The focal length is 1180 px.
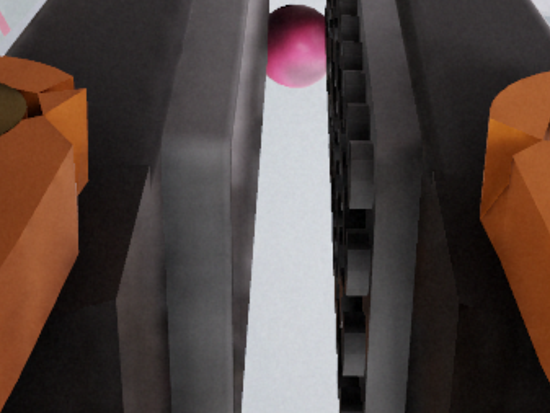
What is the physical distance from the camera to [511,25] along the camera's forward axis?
6.1cm

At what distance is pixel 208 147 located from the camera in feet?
0.17

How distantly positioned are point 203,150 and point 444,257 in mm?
13

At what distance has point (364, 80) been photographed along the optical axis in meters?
0.06

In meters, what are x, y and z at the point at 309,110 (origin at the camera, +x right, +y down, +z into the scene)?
(0.008, -0.022, 0.267)

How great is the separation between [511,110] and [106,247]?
0.049 feet

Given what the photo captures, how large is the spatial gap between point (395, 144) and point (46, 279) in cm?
1.9

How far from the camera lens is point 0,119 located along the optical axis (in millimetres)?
40

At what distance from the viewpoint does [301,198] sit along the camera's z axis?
25.9 cm

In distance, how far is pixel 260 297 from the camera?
25.0 cm

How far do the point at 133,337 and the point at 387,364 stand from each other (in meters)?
0.02

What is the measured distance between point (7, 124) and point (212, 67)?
0.02m

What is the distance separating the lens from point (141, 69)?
0.182ft

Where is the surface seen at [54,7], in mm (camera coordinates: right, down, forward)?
(-12, -10, 62)

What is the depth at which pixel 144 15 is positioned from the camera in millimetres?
62

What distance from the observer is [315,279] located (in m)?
0.25

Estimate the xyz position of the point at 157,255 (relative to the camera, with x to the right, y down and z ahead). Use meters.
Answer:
(-0.005, 0.002, 0.051)
